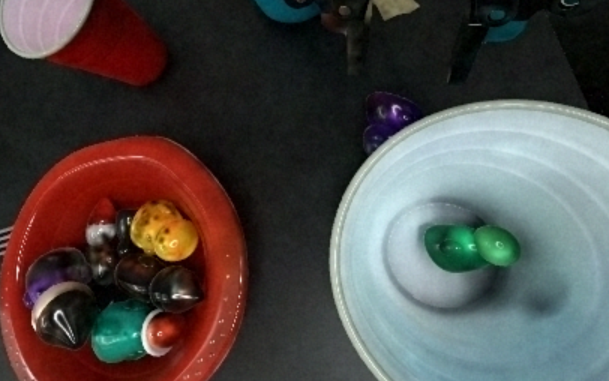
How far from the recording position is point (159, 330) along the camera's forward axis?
0.660 feet

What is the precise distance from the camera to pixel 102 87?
28.3cm

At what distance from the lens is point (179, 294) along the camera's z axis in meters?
0.204

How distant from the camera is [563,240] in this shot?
162 millimetres

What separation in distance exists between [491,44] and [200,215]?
0.678 feet

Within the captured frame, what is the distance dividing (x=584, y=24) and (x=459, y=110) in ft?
3.501

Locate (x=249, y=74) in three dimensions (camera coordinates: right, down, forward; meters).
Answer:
(-0.047, -0.090, 0.260)

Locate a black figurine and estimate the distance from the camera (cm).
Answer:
(156, 287), 20.5 cm

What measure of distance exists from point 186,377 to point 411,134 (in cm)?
16.9

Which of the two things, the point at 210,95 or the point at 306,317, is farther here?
the point at 210,95

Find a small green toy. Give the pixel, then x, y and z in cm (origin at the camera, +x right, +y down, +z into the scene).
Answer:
(446, 245), at (6.7, 2.6, 19.9)

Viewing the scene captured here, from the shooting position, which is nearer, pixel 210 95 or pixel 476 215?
pixel 476 215

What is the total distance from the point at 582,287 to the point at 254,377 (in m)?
0.178

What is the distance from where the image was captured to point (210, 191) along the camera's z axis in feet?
0.659

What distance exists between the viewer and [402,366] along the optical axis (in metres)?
0.123

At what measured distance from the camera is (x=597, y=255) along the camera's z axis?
144 millimetres

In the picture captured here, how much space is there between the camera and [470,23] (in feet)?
0.465

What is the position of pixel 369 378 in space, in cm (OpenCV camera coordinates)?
(3.1, 10.6, 22.3)

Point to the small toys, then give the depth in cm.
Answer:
(72,323), 19.2 cm

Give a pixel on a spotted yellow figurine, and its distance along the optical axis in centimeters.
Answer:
(179, 234), 21.2 centimeters

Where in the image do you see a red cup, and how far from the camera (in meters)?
[62,24], 0.225 meters
